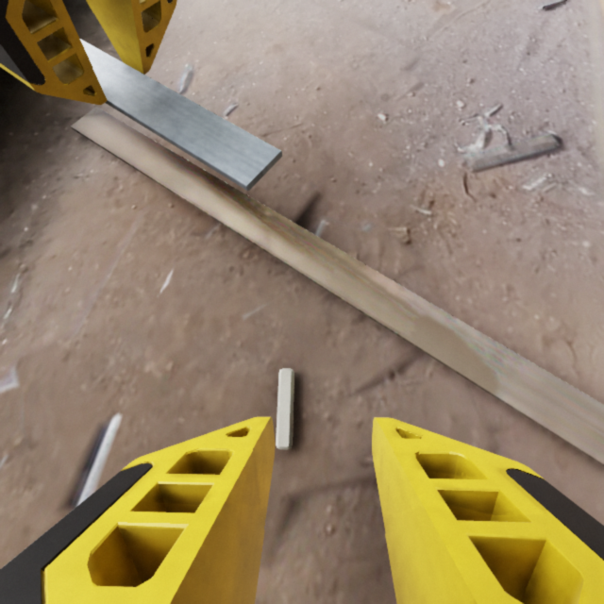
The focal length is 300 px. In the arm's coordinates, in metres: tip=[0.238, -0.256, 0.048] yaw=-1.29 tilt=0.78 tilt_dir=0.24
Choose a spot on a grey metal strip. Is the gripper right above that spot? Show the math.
Grey metal strip: at (183, 113)
Going straight down, the gripper lands at: (319, 429)
Offset right in the picture ≈ -0.063 m
Offset up in the picture ≈ 0.137 m
Picture right, in the arm's axes = (cos(yaw), sin(yaw)) = (cos(-1.29), sin(-1.29)) = (0.277, -0.961)
Picture up, in the arm's axes = (-sin(yaw), cos(yaw)) = (0.961, 0.277)
Move = offset right * picture right + offset up * picture up = -0.063 * (0.277, -0.961) + 0.137 * (0.961, 0.277) = (0.114, 0.098) m
Target = tip + move = (0.238, -0.256) + (0.114, 0.098) = (0.352, -0.158) m
Distance to move = sqrt(0.114^2 + 0.098^2) = 0.150 m
Lined up (within 0.02 m)? 0.150 >= 0.02, so no
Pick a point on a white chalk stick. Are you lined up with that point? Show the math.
White chalk stick: at (285, 394)
Going straight down, the gripper lands at: (319, 429)
Offset right in the picture ≈ -0.016 m
Offset up in the picture ≈ 0.014 m
Picture right, in the arm's axes = (cos(yaw), sin(yaw)) = (cos(-1.29), sin(-1.29)) = (0.277, -0.961)
Picture up, in the arm's axes = (-sin(yaw), cos(yaw)) = (0.961, 0.277)
Move = offset right * picture right + offset up * picture up = -0.016 * (0.277, -0.961) + 0.014 * (0.961, 0.277) = (0.009, 0.019) m
Target = tip + move = (0.238, -0.256) + (0.009, 0.019) = (0.247, -0.237) m
Distance to move = sqrt(0.009^2 + 0.019^2) = 0.021 m
Lined up (within 0.02 m)? 0.021 >= 0.02, so no
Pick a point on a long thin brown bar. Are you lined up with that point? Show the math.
Long thin brown bar: at (381, 298)
Going straight down, the gripper lands at: (319, 429)
Offset right in the picture ≈ 0.033 m
Offset up in the picture ≈ 0.061 m
Picture right, in the arm's axes = (cos(yaw), sin(yaw)) = (cos(-1.29), sin(-1.29)) = (0.277, -0.961)
Picture up, in the arm's axes = (-sin(yaw), cos(yaw)) = (0.961, 0.277)
Move = offset right * picture right + offset up * picture up = 0.033 * (0.277, -0.961) + 0.061 * (0.961, 0.277) = (0.068, -0.015) m
Target = tip + move = (0.238, -0.256) + (0.068, -0.015) = (0.306, -0.271) m
Distance to move = sqrt(0.068^2 + (-0.015)^2) = 0.070 m
Lined up (within 0.02 m)? 0.070 >= 0.02, so no
